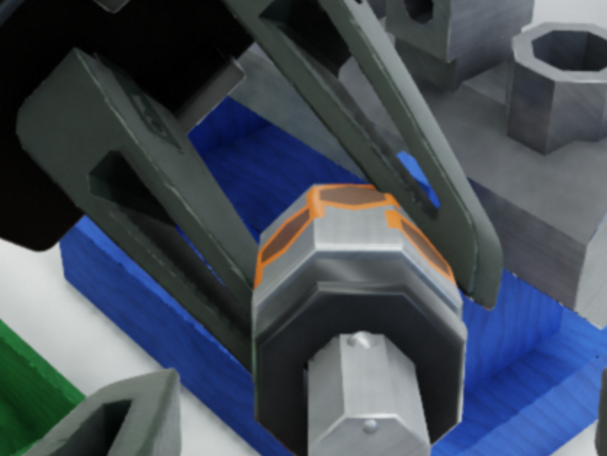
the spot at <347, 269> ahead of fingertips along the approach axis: 2.1 centimetres.
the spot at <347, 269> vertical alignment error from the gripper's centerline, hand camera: Up: 0.9 centimetres.
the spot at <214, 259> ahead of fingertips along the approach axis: 5.6 centimetres.
